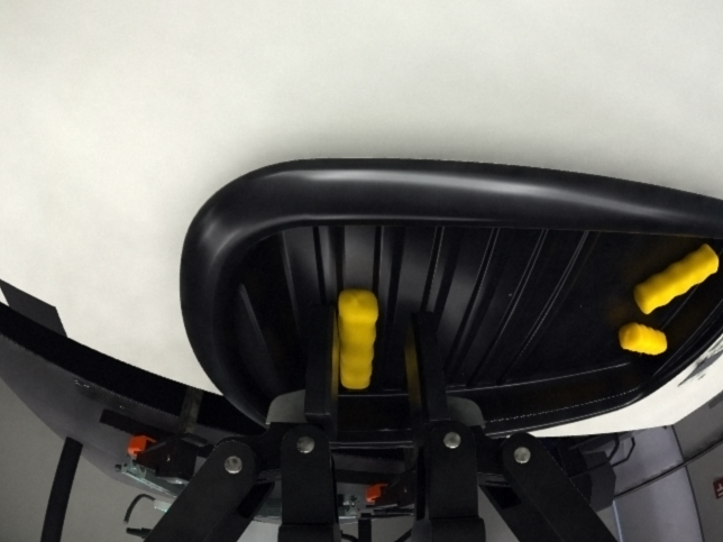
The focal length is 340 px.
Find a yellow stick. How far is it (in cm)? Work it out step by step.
Position in the image: (353, 364)
Opposite edges: (339, 338), (374, 338)
Apparent span = 374 − 339 = 35 px
Physical span ≈ 1.2 cm
Distance from the camera = focal length × physical span / apparent span = 340 × 1.2 / 35 = 11.7 cm
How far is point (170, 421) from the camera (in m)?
0.19
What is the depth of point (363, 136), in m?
0.08
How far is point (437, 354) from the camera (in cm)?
9.3
